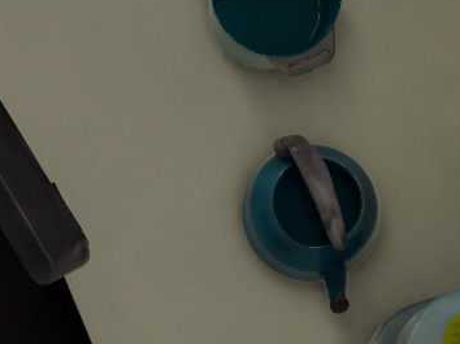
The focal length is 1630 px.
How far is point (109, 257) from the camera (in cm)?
143.0
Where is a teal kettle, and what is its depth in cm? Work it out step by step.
Position in the image: (307, 194)
Edge pixels: (252, 174), (367, 252)
Size in the image = sqrt((367 - 252)^2 + (252 - 174)^2) = 139 px
Actual size ≈ 11.9 cm
Distance = focal length * actual size / size in the image = 1630 * 11.9 / 139 = 139.5 cm
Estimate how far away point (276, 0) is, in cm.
148.4
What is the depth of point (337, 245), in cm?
131.0
